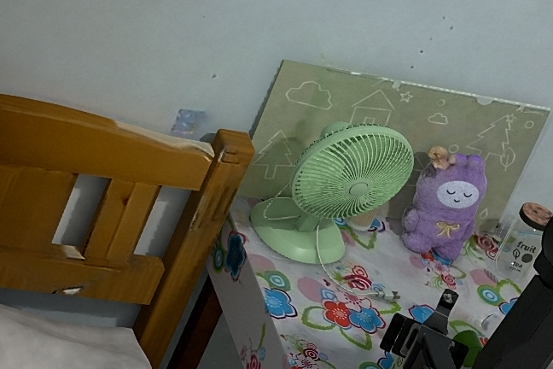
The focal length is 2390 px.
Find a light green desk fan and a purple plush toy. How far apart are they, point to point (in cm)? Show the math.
Light green desk fan: at (328, 181), depth ~ 424.2 cm
Purple plush toy: at (433, 228), depth ~ 456.6 cm
Offset across the image ~ 21.5 cm
Depth offset = 456.6 - 424.2 = 32.4 cm
Total distance = sqrt(offset across the image**2 + depth offset**2) = sqrt(21.5**2 + 32.4**2) = 38.9 cm
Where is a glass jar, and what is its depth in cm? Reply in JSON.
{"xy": [526, 239], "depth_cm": 457.9}
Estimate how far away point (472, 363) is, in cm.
434.5
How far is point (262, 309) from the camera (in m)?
4.27
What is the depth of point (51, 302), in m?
4.58
